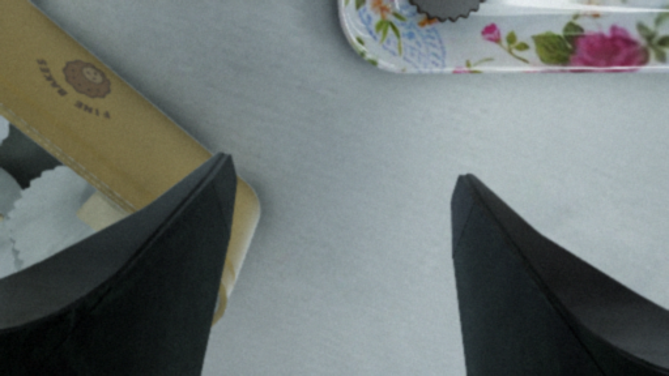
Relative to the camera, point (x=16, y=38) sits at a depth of 22.3 centimeters.
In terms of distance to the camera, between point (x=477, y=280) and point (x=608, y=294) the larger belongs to point (x=477, y=280).
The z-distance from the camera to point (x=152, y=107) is 25.6 centimeters.
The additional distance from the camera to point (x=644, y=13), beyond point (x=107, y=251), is 13.6 centimeters.
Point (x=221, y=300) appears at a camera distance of 22.1 centimeters.
